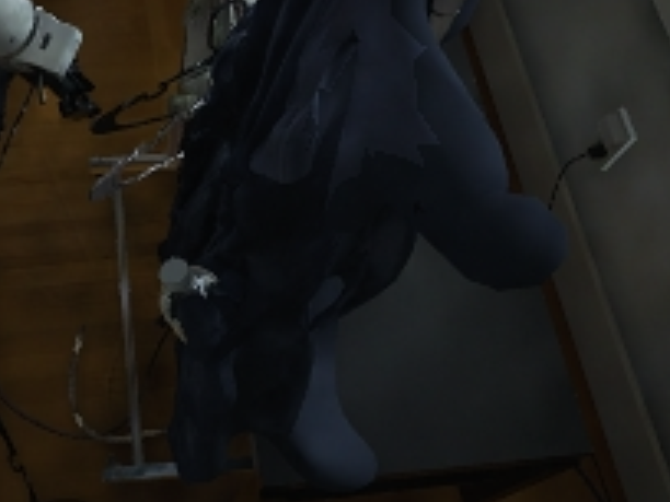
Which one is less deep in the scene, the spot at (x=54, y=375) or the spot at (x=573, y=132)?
spot at (x=54, y=375)

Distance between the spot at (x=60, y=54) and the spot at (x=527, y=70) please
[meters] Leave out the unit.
1.45

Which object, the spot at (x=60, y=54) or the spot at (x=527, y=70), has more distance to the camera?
spot at (x=527, y=70)

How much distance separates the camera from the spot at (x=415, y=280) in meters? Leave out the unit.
1.57

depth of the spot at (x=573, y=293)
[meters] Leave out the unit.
2.11

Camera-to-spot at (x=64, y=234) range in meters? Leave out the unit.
1.94

